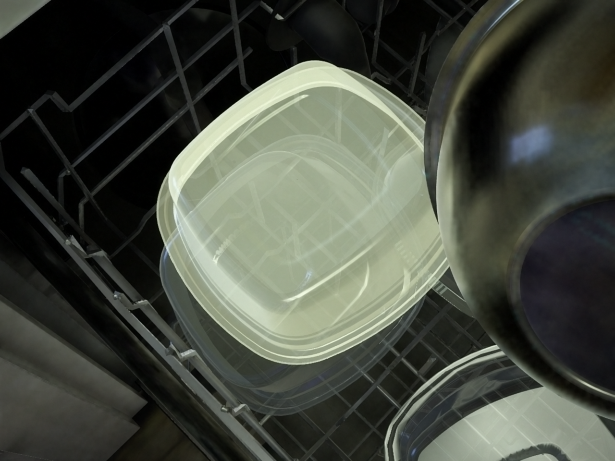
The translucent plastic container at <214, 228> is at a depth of 18.8 in.
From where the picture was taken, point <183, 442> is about 43.2 in away.
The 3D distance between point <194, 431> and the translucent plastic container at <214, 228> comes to 4.8 in.
